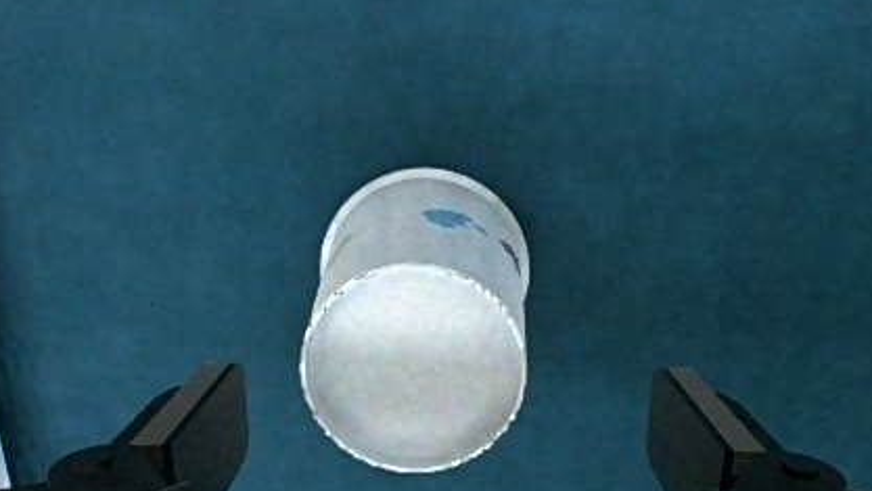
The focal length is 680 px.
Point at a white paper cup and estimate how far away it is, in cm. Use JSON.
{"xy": [410, 404], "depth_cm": 16.7}
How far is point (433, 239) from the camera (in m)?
0.169
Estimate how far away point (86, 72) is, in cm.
22.1
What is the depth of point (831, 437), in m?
0.263
